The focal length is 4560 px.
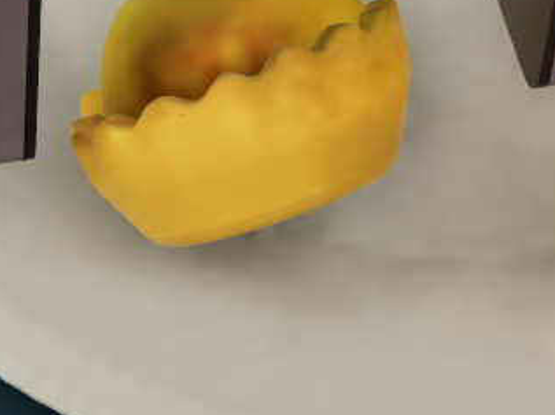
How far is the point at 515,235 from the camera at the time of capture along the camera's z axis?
614mm

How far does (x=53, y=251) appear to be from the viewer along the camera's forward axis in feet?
1.986

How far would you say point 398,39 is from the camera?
59.0 centimetres

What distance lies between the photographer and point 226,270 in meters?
0.609

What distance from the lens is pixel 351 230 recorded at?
0.615m

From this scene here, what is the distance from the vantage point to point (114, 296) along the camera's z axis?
1.977 feet

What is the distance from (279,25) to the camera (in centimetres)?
58.3

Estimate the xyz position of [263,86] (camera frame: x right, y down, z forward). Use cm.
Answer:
(-0.2, -1.5, 57.7)

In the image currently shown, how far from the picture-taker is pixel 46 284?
0.602 m

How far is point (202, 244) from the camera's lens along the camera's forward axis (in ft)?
2.006
